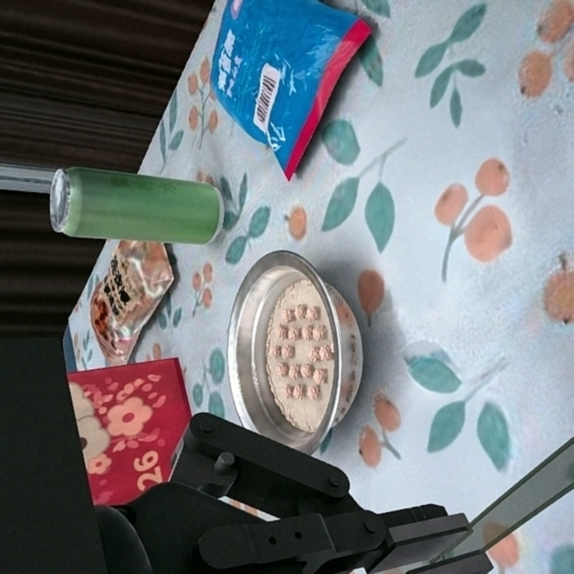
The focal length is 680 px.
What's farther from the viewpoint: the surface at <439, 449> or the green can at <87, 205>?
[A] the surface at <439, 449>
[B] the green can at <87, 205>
B
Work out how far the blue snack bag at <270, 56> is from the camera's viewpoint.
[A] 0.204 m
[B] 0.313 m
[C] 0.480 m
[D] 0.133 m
C
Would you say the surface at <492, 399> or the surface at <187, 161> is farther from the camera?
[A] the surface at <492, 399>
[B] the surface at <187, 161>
B
